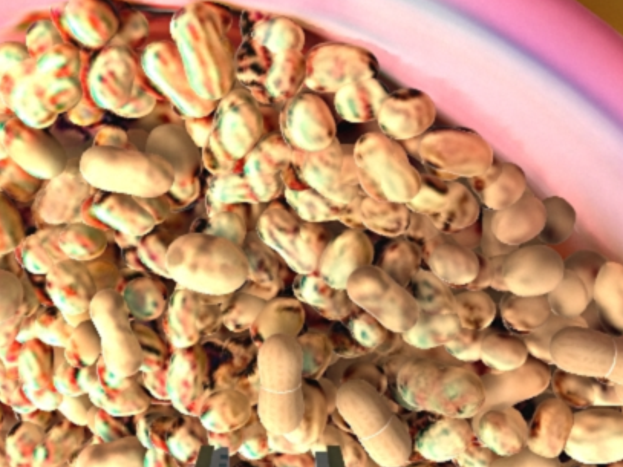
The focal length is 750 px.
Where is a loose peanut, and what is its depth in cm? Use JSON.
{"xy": [149, 179], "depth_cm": 21.0}
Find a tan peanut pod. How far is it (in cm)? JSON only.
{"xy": [274, 374], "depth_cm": 21.8}
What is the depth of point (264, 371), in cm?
22.0
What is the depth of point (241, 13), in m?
0.209
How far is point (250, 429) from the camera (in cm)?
24.1
